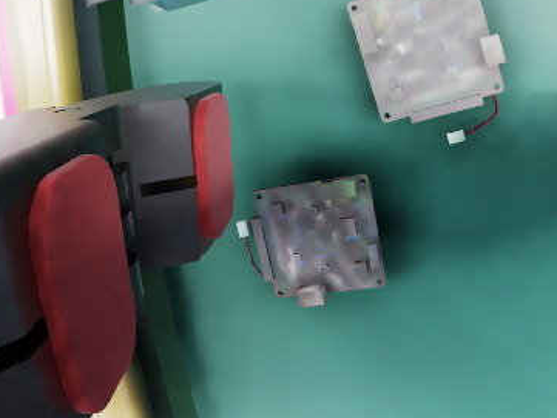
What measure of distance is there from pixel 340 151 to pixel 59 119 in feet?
0.38

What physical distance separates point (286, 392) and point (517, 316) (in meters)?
0.10

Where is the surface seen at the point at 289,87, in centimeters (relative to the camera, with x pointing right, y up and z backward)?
(0.3, 4.0, -20.2)

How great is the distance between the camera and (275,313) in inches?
9.00

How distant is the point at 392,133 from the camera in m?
0.20

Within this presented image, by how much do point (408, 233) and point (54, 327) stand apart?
0.15m

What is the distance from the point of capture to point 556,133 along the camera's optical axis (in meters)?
0.18

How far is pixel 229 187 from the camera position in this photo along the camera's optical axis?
0.16 m

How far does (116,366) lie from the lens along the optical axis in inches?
3.54

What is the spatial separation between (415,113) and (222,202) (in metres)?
0.06

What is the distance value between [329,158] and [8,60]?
11.3cm

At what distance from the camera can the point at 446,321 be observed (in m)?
0.21

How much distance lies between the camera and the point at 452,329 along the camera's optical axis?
8.42 inches

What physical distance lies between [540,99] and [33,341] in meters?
0.17

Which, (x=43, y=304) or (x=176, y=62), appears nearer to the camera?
(x=43, y=304)

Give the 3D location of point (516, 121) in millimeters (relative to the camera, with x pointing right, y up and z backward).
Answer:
(76, 30, -187)

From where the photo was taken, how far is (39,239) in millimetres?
70

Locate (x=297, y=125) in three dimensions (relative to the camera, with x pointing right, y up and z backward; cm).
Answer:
(0.6, 2.8, -20.6)

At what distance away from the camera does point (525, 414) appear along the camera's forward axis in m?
0.22
